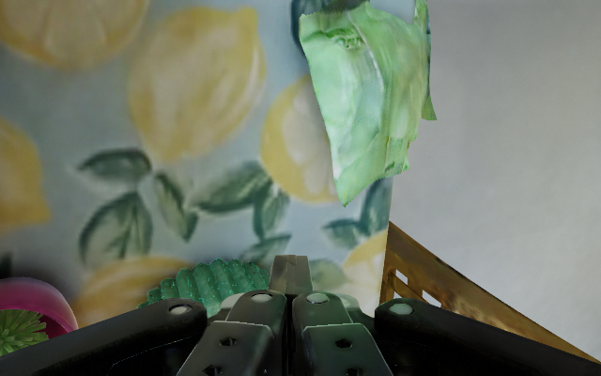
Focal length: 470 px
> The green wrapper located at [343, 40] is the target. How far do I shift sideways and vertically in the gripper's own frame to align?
right by 23 mm / up by 87 mm
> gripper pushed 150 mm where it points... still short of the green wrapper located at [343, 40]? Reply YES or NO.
NO
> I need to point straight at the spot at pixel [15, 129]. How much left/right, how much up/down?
left by 123 mm / up by 46 mm
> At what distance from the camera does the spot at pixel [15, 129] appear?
roughly 208 mm
